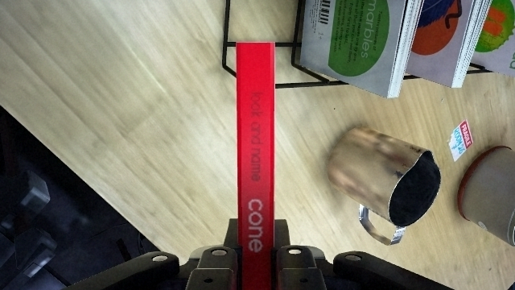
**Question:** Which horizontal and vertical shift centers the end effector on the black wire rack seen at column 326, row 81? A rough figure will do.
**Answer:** right by 5 cm / up by 7 cm

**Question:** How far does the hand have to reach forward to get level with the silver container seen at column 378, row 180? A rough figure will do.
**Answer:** ~21 cm

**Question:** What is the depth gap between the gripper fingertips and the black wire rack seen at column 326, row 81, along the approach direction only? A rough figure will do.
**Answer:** ~16 cm

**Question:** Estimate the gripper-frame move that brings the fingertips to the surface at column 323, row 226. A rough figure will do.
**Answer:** right by 7 cm / down by 9 cm / forward by 29 cm

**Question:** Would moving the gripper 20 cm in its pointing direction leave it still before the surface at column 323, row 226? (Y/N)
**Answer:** Y

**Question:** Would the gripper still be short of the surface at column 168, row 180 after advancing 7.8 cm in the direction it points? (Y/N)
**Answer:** Y

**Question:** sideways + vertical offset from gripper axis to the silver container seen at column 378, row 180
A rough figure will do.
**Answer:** right by 11 cm / down by 2 cm

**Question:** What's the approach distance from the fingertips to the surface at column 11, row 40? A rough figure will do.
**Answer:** ~10 cm

